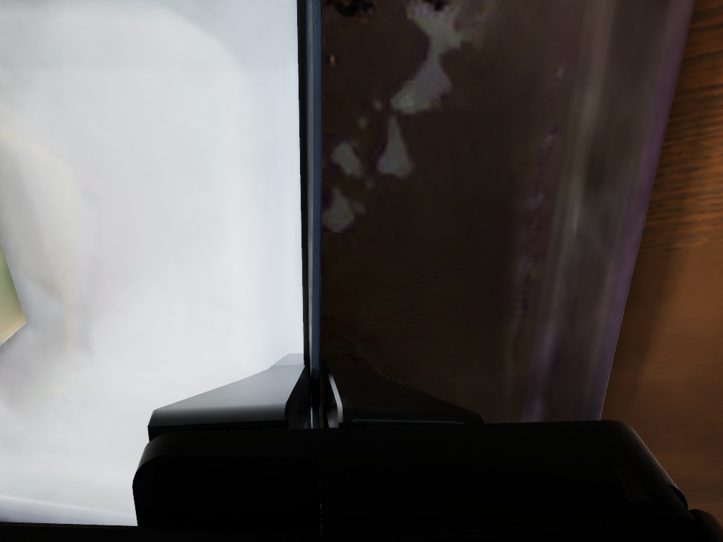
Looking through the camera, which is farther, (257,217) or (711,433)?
(711,433)

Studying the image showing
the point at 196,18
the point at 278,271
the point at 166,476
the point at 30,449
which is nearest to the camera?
the point at 166,476

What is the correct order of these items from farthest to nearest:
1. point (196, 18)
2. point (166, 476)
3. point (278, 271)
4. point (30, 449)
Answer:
point (30, 449) → point (278, 271) → point (196, 18) → point (166, 476)

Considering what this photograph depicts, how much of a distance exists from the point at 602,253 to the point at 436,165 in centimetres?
4.6

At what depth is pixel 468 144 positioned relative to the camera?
0.572ft

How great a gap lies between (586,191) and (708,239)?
1.45 inches

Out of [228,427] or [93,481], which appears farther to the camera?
[93,481]

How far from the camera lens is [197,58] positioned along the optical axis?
0.492 ft

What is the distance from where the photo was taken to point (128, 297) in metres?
0.18

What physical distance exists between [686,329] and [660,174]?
0.05m

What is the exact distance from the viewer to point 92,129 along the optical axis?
0.16m

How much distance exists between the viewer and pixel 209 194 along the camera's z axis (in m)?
0.16

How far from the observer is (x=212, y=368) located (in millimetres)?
186

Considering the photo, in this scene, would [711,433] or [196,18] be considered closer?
[196,18]

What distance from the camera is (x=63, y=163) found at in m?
0.17

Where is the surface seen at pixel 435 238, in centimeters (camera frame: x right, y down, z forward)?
(2.0, -0.9, 18.8)

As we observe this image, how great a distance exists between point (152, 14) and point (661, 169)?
12.6cm

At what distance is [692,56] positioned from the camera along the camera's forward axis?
0.16 m

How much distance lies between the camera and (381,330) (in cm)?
20.5

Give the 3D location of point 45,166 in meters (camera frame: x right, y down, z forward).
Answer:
(-0.078, -0.026, 0.166)

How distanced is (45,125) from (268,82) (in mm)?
56

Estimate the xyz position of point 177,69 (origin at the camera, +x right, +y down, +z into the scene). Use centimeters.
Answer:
(-4.1, -4.5, 15.1)

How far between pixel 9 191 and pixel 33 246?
0.01m
